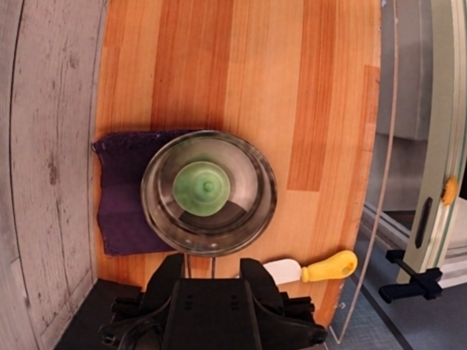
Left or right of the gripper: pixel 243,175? Right
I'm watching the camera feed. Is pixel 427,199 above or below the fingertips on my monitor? Above
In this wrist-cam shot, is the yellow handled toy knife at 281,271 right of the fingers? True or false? True
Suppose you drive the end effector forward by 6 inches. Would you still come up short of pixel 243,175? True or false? False
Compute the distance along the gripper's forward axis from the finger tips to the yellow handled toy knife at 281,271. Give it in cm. 7.6 centimeters
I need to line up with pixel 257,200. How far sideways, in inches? Right 1.4 inches
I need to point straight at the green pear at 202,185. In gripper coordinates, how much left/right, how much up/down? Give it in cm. Left 0.6 centimeters, up 5.1 centimeters
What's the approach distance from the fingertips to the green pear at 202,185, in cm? 2.0 centimeters
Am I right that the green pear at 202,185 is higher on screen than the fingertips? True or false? True
